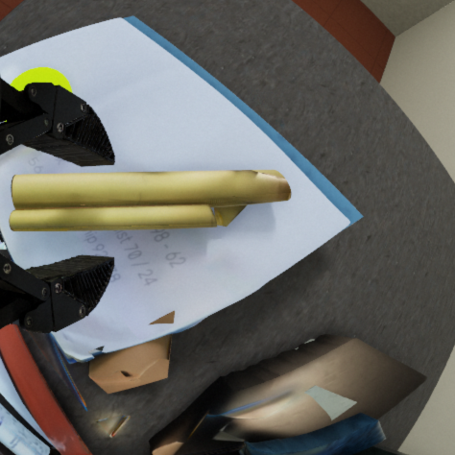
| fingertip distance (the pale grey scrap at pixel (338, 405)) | 35.2 cm |
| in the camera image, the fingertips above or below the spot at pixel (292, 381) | Above |
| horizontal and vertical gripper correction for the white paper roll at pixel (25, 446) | Left: 12.5 cm, down: 25.6 cm |
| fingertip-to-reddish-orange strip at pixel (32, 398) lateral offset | Left: 11.5 cm |
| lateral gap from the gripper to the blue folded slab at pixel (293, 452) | Right: 15.6 cm |
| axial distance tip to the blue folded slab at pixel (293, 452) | 8.7 cm |
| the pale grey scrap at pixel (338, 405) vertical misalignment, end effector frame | Down: 24.2 cm |
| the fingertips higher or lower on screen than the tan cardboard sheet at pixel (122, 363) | Higher |
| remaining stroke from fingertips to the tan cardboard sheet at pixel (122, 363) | 6.2 cm |
